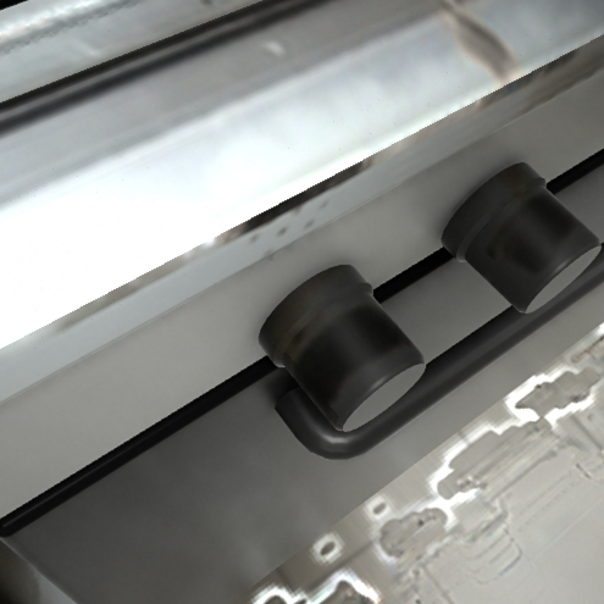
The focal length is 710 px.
1. Depth reading at the stove knob at 338,309? Give it in centimetres.
20.8 centimetres
2. Tell me the distance from the camera to point 477,148. Give it in centimetres.
21.7 centimetres
3. Which is at less depth: point 381,284 or point 386,45?
point 386,45
4. Estimate the distance between the camera and point 160,269. Give it in centimetres.
14.0 centimetres
5. For this image, determine the depth of point 510,142. Give it in centimetres.
23.0 centimetres
6. What is the direct line distance between the stove knob at 338,309 and point 381,284? Give it in centimetres.
6.4 centimetres
7. What's the distance from my viewpoint to point 437,56? Give it in centimetres.
16.8 centimetres
8. Depth estimate for point 294,566, please. Give it in centimetres.
95.7 centimetres
